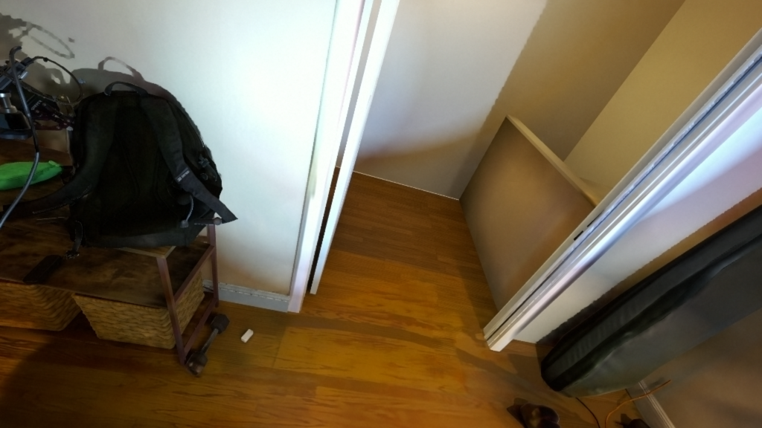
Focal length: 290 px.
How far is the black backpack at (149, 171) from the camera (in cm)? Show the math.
Actual size ~ 44.7 cm
Opposite edges: (104, 248), (184, 114)
Size in pixels = sqrt((184 - 104)**2 + (248 - 114)**2) = 156 px
Depth = focal length * actual size / size in pixels = 290 * 44.7 / 156 = 83.1 cm
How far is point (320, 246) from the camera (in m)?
2.12
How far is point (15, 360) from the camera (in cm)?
115.6
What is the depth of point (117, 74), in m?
0.91
